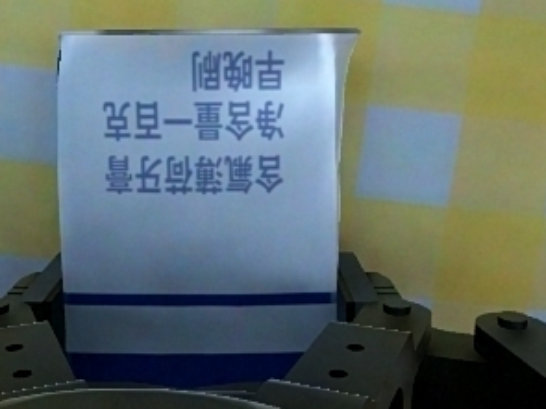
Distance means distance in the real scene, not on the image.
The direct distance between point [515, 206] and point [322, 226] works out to 9.8 centimetres.
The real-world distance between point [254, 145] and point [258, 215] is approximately 1.3 centimetres.
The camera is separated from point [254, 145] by 13.8 centimetres.
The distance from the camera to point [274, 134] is 13.7 centimetres.
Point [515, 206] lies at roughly 22.1 centimetres from the camera.
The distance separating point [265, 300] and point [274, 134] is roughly 3.2 centimetres.
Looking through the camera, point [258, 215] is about 14.1 centimetres away.
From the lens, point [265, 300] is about 14.6 centimetres away.
